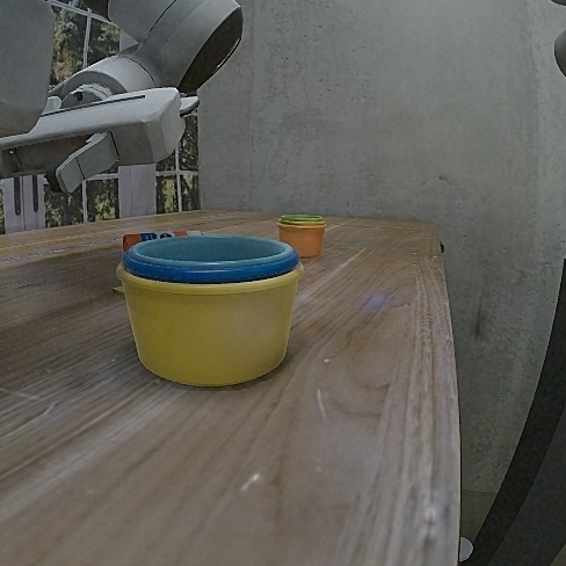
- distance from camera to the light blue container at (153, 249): 19 centimetres
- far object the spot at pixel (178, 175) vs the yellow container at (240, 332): The spot at pixel (178, 175)
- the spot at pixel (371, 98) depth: 96 centimetres
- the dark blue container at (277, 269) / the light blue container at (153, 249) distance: 8 centimetres
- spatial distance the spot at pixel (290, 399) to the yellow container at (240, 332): 3 centimetres
